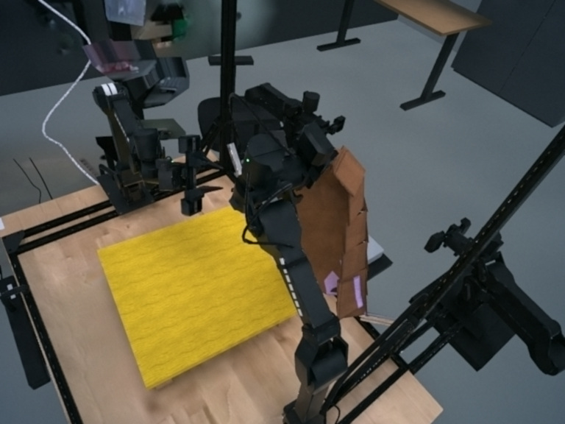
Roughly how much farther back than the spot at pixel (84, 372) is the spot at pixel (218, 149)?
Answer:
1.12 metres
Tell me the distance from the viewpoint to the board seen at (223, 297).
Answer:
1.03 metres
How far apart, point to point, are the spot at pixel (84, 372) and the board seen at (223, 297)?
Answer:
0.38 metres
